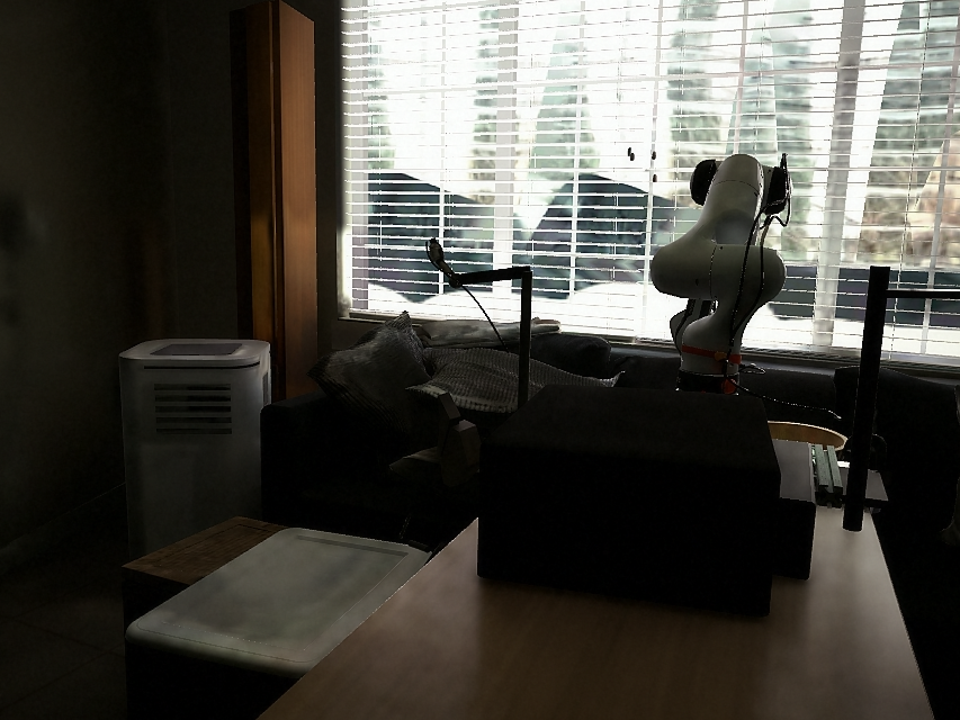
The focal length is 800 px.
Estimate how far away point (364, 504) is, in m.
2.13
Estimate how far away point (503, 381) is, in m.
2.02
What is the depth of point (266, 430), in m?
2.24
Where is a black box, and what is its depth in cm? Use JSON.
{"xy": [600, 513], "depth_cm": 97.4}
